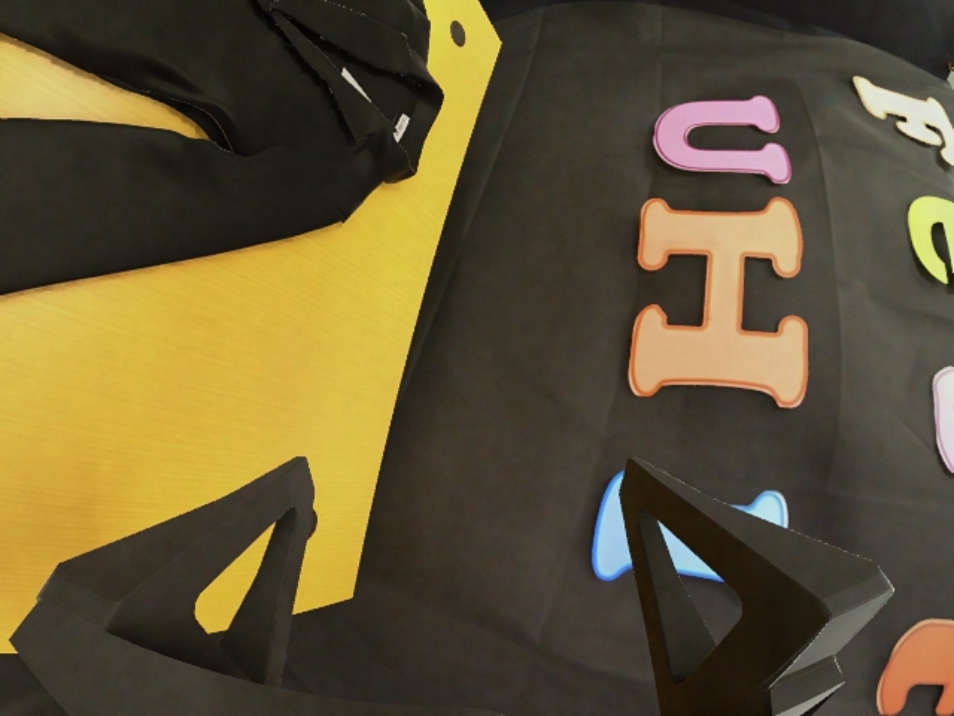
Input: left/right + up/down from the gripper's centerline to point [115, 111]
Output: 31.6 cm to the left, 17.2 cm up
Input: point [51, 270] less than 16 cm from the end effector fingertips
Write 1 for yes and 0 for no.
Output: 0
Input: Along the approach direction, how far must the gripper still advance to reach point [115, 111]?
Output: ~23.5 cm
